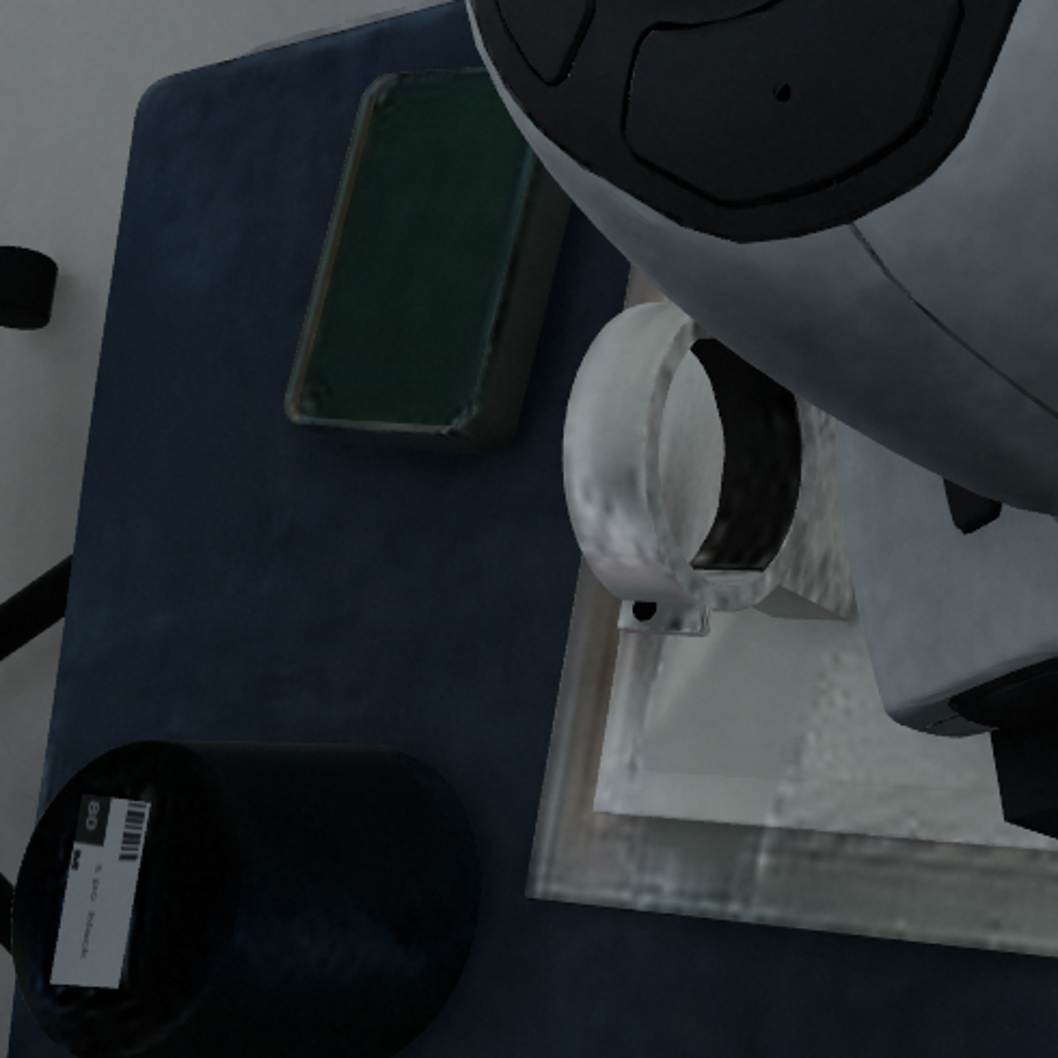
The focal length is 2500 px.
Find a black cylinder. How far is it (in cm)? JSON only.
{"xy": [294, 916], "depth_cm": 62.0}
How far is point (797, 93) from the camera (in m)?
0.222
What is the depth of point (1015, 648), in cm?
35.5
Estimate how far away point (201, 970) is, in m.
0.610
